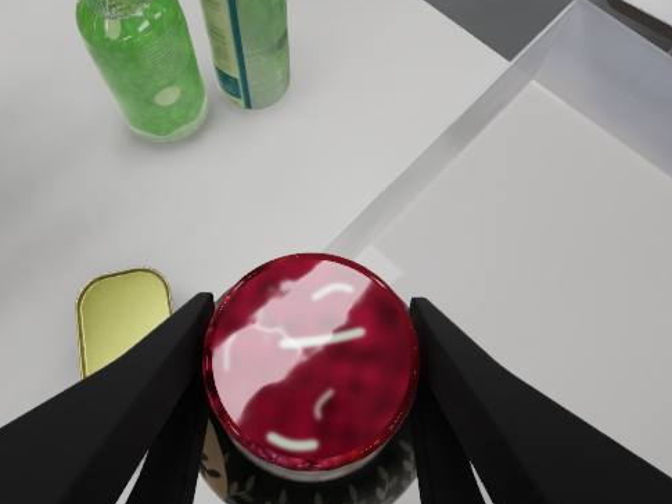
depth at the spot at pixel (11, 146):
16.3 inches.
depth at the green bottle at (240, 21):
13.4 inches.
depth at the spot at pixel (315, 327):
3.8 inches.
